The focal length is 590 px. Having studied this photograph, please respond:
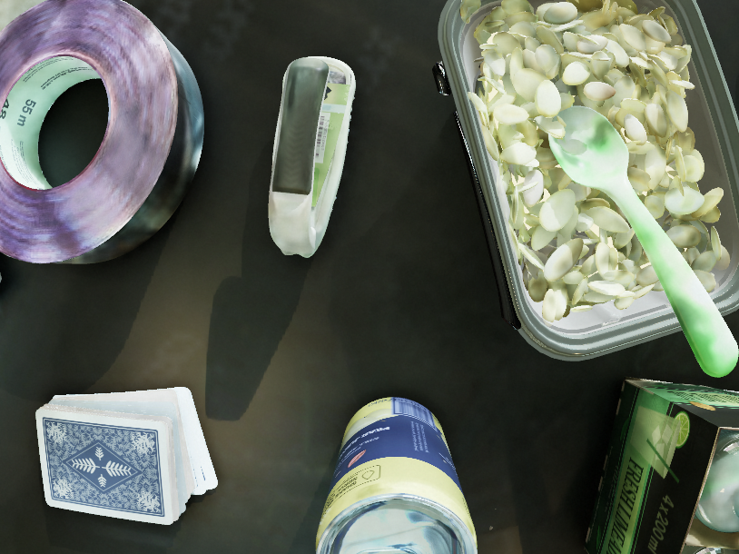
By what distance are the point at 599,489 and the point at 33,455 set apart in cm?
35.9

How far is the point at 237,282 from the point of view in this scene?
0.325m

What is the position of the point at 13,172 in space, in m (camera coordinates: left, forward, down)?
(0.204, 0.291, -0.060)

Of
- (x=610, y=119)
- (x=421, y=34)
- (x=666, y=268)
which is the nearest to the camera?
(x=666, y=268)

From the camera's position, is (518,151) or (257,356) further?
(257,356)

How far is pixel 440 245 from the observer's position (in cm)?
32.1

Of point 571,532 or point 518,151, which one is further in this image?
point 571,532

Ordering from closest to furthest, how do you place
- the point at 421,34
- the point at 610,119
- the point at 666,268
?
the point at 666,268 → the point at 610,119 → the point at 421,34

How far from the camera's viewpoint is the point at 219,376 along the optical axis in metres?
0.326

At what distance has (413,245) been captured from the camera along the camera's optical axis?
12.66 inches

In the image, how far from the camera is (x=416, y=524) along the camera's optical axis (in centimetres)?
17.9

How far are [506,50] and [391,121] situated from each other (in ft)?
0.261

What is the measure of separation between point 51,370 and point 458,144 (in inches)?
11.16

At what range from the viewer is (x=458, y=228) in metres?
0.321

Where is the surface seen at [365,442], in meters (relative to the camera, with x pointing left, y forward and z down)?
(0.002, 0.240, 0.070)

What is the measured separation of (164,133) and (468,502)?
0.862 feet

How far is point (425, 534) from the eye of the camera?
0.179 meters

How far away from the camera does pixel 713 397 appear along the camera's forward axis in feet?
0.895

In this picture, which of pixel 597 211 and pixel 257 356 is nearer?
pixel 597 211

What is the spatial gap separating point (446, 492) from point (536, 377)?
0.149 meters

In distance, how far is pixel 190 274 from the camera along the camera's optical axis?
0.326 meters

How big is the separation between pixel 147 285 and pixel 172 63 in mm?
128

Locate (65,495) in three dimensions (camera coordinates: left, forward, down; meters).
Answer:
(0.186, 0.309, 0.132)
